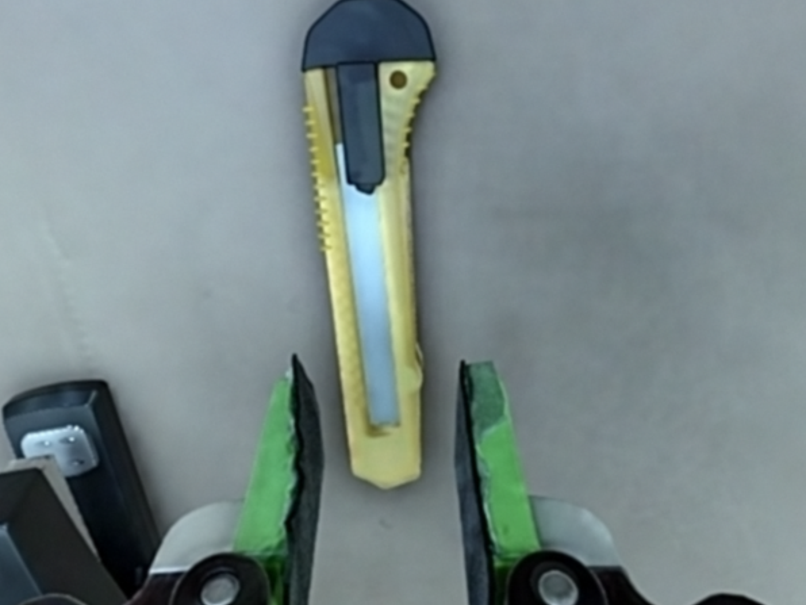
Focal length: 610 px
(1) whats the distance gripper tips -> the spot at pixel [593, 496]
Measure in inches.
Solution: The gap is 5 inches.
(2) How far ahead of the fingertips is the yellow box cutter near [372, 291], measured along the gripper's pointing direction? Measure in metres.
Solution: Something like 0.06 metres.
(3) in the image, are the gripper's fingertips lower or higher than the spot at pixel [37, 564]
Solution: In the image, the gripper's fingertips appear higher than the spot at pixel [37, 564].
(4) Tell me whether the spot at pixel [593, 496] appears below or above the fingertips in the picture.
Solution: The spot at pixel [593, 496] appears below the fingertips in the picture.
